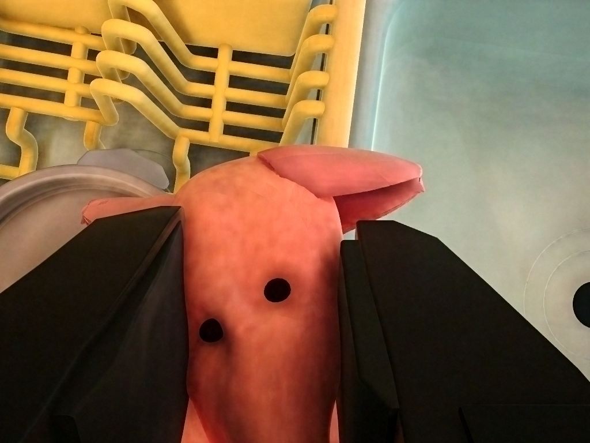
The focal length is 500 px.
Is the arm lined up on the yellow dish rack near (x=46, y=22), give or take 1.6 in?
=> no
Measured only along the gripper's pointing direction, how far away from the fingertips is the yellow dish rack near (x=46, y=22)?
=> about 4.4 in
